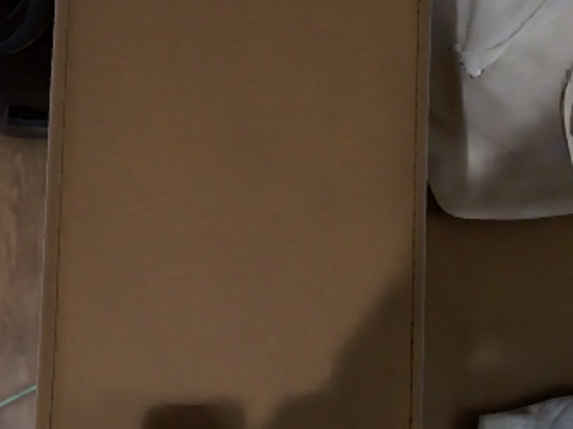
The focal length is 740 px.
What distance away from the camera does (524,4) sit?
11.95 inches

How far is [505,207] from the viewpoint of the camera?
422 millimetres

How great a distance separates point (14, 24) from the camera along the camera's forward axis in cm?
55.5

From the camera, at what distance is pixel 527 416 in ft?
1.315

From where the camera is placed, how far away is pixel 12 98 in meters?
0.708

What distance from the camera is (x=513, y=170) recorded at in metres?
0.395

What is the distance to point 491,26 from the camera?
1.036 ft

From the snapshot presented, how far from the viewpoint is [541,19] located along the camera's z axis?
30.6 cm
